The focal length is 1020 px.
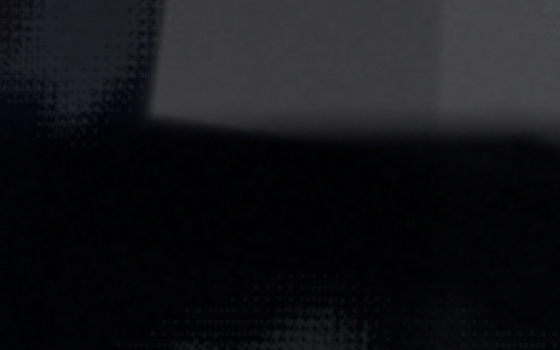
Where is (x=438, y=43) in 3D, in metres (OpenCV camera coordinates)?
(0.011, -0.009, 0.073)

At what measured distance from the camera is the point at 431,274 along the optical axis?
0.081 m

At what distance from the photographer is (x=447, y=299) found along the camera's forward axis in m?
0.082

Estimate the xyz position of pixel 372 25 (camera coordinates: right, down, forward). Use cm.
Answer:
(0.7, -1.1, 7.2)

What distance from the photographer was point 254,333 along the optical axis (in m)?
0.084

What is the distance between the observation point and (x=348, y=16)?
72mm

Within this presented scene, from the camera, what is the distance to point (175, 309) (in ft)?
0.272

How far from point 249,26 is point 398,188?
17 mm

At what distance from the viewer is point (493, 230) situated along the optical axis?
0.079 m

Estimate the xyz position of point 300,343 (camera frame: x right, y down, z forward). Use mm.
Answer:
(2, 14, 84)

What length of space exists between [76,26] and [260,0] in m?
0.013

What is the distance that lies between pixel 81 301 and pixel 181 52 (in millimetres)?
23

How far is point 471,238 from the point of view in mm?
79

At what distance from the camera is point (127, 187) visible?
7.8 centimetres

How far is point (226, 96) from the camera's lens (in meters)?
0.075
